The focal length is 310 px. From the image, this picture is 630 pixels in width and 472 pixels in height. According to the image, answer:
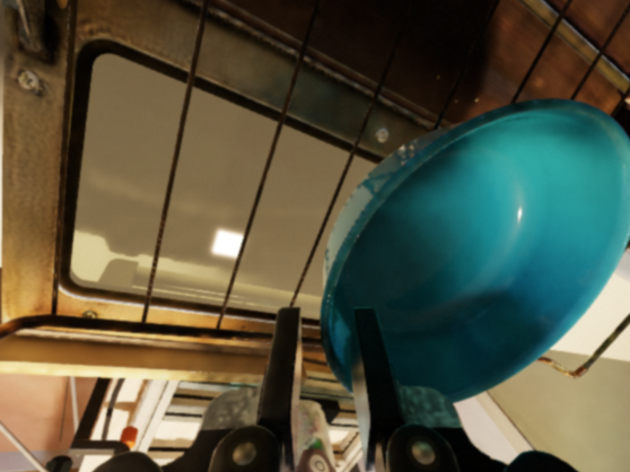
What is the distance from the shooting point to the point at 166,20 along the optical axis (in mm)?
139

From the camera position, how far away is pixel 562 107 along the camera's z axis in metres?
0.076

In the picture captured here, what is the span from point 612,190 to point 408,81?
0.370ft

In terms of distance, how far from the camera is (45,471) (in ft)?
1.894

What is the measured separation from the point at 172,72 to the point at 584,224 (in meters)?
0.187

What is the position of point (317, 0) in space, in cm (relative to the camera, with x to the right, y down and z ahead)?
(0.1, -6.4, 8.7)

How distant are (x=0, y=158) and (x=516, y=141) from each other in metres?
0.293

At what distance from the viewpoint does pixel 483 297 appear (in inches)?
5.80

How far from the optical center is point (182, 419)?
1.702 ft

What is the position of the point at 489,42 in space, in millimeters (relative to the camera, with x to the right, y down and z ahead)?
(102, -112, 182)

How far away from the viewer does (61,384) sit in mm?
1400

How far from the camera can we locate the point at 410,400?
67 mm

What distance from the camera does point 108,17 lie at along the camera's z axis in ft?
0.439

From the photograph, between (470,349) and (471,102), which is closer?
(470,349)

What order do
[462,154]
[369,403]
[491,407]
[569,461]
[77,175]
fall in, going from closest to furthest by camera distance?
1. [369,403]
2. [462,154]
3. [77,175]
4. [569,461]
5. [491,407]

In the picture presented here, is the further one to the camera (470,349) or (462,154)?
(470,349)

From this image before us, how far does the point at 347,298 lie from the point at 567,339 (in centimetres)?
58.6
